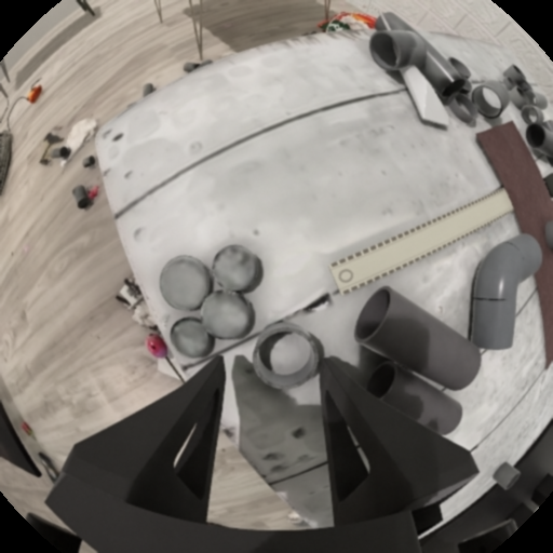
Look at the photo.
I want to know how far the long flat beige strip at pixel <416, 239> is from the camera. [centimetres] Roughly is fine.

It's about 12 cm away.

How far into the scene is the grey pipe cap at pixel <229, 320>, counting from the camera (centimetres)? Roughly is fine.

11 cm, roughly.

need distance the grey ring coupling at pixel <287, 383> to the grey pipe cap at pixel <229, 320>
[centimetres] Roughly is fine.

Approximately 4 cm.

In this image, which is closer: the grey pipe elbow at pixel <523, 248> or pixel <531, 230>?

The grey pipe elbow at pixel <523, 248> is closer.

How far is the grey pipe elbow at pixel <523, 248> located from the long flat beige strip at pixel <416, 239> (centimetres)? Roughly is fine.

It's about 8 cm.

Estimate, in the real 3D scene, the distance from pixel <531, 230> to pixel <383, 104>. [centimetres] Roughly is fine.

Around 16 cm, point to point.

distance from camera to pixel <383, 104> (centimetres)? Roughly is fine.

12 cm.

